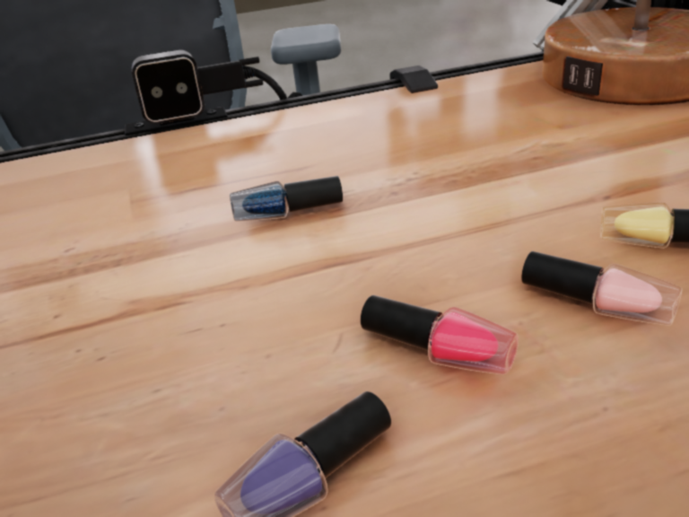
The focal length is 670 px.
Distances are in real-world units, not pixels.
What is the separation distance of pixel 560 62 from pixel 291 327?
321 mm

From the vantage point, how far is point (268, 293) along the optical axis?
0.314 metres

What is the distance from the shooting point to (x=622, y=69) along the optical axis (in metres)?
0.456

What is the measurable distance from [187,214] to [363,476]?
21.6cm

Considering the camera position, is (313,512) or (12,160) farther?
(12,160)

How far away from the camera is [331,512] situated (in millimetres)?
211

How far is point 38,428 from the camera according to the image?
0.830 feet

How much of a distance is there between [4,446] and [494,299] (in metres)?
0.205

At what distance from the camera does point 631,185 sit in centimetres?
37.1

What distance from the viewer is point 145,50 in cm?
122.4

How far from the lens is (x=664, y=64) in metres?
0.446

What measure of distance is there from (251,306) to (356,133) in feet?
0.661

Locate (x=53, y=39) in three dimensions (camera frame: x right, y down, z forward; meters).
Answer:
(-0.509, -0.382, 1.166)

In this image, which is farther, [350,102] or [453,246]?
[350,102]

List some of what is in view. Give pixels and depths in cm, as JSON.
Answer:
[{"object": "pale yellow nail polish", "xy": [614, 221], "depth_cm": 31.3}, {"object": "pale pink nail polish", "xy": [654, 296], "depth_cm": 26.2}, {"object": "dark blue nail polish", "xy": [264, 195], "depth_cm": 36.2}, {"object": "purple-blue nail polish", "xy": [263, 481], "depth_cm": 20.2}, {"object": "table lamp", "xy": [632, 61], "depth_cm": 45.1}]

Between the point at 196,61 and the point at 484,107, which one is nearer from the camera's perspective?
the point at 484,107

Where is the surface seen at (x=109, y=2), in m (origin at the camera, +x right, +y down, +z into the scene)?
(-0.417, -0.454, 1.181)

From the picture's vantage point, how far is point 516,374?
0.255 metres
